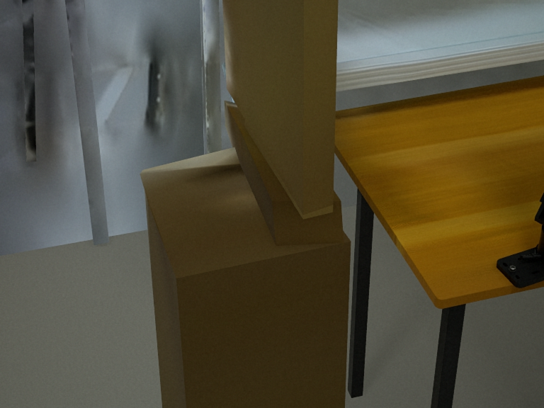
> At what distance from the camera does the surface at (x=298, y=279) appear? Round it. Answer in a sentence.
The surface at (x=298, y=279) appears at a camera distance of 6 ft.
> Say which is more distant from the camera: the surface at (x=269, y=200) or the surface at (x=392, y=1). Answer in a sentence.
Of the surface at (x=269, y=200) and the surface at (x=392, y=1), the one farther from the camera is the surface at (x=392, y=1).
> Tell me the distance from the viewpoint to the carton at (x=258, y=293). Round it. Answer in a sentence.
The range from the camera to the carton at (x=258, y=293) is 6 ft.
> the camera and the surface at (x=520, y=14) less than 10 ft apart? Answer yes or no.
Yes.
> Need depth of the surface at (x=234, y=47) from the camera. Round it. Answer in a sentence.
The z-distance from the camera to the surface at (x=234, y=47) is 7 ft.
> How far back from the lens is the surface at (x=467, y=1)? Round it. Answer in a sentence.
The depth of the surface at (x=467, y=1) is 7 ft.
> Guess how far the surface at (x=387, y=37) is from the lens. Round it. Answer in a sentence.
Measured from the camera, the surface at (x=387, y=37) is 7 ft away.
